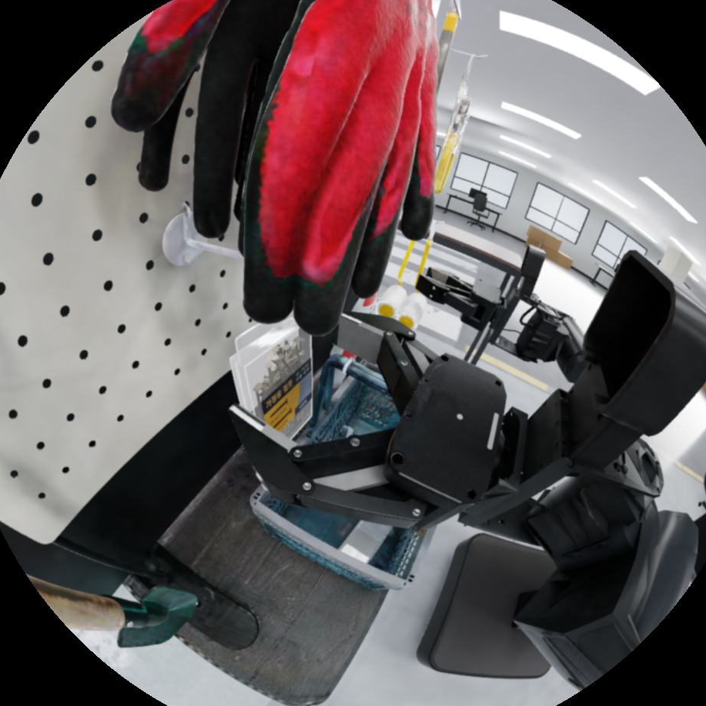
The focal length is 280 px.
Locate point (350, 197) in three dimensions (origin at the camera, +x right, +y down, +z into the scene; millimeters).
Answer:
(-1, -38, 61)

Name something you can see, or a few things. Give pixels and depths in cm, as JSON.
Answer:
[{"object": "garden trowel", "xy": [168, 600], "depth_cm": 10.6}, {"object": "yellow handled pliers", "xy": [456, 125], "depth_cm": 27.2}]

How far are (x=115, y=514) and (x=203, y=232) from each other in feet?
1.11

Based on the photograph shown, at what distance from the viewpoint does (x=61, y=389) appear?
0.09 m

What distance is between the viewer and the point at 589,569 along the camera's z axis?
0.255 feet

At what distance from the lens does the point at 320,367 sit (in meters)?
0.65

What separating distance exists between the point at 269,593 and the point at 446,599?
2.558 feet

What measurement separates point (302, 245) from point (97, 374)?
0.503ft

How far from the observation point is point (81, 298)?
0.300 feet

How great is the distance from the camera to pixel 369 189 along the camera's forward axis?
65 millimetres

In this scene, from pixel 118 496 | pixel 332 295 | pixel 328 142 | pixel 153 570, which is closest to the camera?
pixel 328 142

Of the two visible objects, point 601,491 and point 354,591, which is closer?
point 601,491

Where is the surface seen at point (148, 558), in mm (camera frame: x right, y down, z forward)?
(-312, 308, 254)

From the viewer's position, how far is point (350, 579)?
12.28 inches

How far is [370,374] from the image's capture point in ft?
0.92

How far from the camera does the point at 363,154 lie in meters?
0.06

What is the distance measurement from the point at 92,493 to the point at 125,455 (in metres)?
0.04
